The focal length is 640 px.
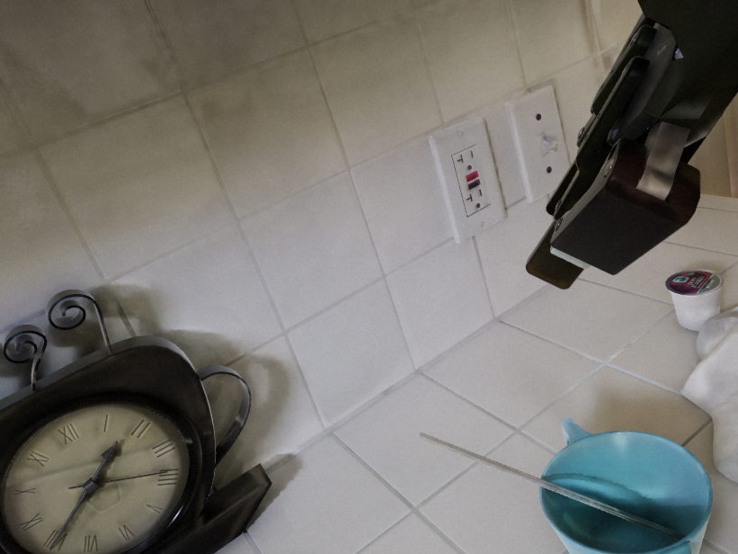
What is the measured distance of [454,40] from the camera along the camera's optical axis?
60.6 cm

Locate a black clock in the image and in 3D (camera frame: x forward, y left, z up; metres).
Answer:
(90, 504), at (0.480, 0.204, -0.166)

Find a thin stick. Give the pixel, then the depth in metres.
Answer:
(637, 521), 0.385 metres

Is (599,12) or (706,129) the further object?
(599,12)

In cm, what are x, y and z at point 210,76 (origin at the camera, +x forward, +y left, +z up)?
(50.1, 12.3, 15.6)

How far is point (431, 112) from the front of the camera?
2.002ft

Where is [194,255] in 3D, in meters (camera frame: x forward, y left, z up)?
(0.525, 0.141, 0.017)

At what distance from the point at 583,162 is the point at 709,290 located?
401 mm

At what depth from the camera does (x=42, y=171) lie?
0.458 m

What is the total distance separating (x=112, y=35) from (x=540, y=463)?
0.453 m

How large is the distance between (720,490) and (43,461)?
1.527 feet

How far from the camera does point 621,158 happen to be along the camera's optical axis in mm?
188

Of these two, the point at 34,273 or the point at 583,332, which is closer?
the point at 34,273

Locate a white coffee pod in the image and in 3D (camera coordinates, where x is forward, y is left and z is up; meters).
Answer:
[687,299], at (0.571, -0.287, -0.020)

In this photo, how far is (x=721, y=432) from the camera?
1.530 ft

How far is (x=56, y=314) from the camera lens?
483 millimetres

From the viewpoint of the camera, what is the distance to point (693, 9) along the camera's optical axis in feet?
0.578

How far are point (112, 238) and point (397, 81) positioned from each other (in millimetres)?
282

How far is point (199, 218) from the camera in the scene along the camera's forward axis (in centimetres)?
52.0

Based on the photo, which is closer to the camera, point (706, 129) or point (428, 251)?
point (706, 129)
